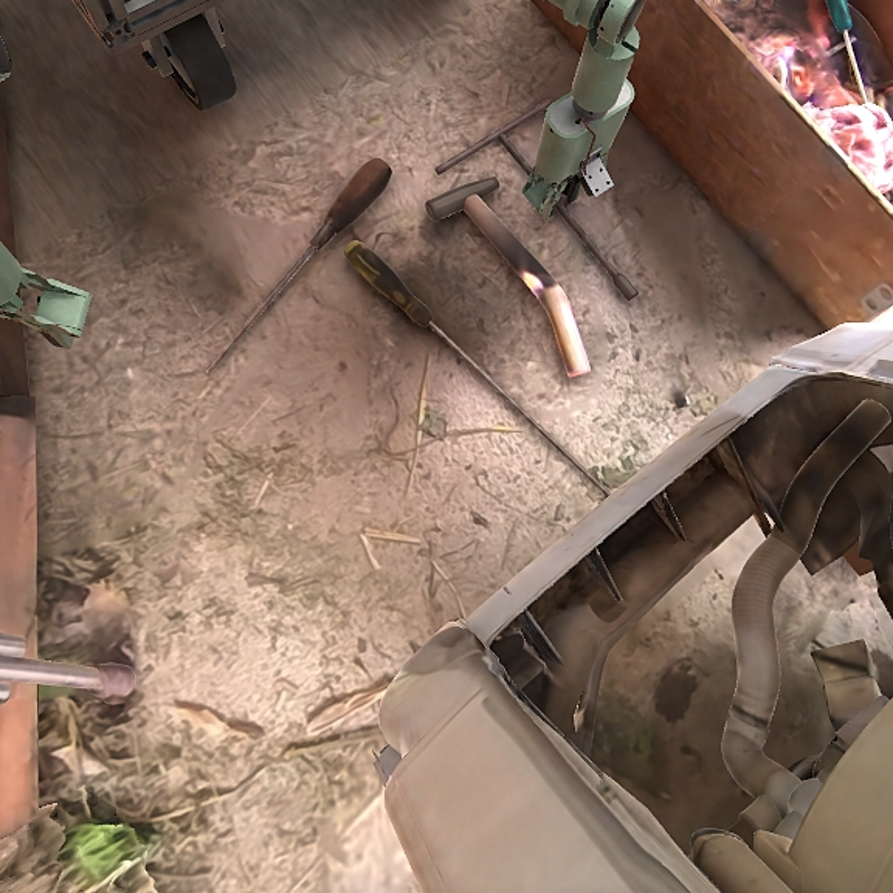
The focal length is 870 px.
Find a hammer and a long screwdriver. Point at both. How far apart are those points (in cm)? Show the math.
Hammer: pixel (563, 329), depth ≈ 100.2 cm
Long screwdriver: pixel (380, 270), depth ≈ 100.3 cm
Difference in the image plane ≈ 22.0 cm
Depth difference = 100.3 - 100.2 = 0.1 cm
Distance = √(difference in the image plane² + depth difference²) = √(22.0² + 0.1²) = 22.0 cm
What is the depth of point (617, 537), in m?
0.726
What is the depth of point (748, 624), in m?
0.712
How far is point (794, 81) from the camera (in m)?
1.067
